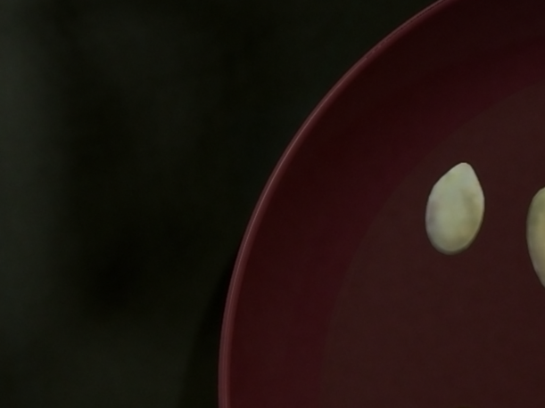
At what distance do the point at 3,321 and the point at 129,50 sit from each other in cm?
6.3

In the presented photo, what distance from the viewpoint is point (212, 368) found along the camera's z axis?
2.210 ft

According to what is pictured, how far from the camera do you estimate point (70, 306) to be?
0.679m

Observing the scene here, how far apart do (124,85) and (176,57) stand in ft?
0.039

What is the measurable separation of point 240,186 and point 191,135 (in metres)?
0.015

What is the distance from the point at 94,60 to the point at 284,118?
41 millimetres

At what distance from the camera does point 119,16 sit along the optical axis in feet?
2.299

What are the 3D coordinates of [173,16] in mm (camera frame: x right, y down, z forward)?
(-20, -38, 700)

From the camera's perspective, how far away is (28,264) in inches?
26.87

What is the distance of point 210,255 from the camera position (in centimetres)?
68.2

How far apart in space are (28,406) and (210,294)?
1.66 inches

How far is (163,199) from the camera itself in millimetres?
686

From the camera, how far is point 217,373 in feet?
2.208

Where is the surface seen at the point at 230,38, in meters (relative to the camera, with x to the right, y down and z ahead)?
(-0.009, -0.034, 0.698)

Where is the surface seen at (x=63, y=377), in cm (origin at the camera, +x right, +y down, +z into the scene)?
(-4.1, 3.4, 67.4)

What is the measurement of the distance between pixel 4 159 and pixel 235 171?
1.83 inches

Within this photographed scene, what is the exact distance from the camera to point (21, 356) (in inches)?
26.60

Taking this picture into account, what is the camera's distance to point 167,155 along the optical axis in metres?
0.690
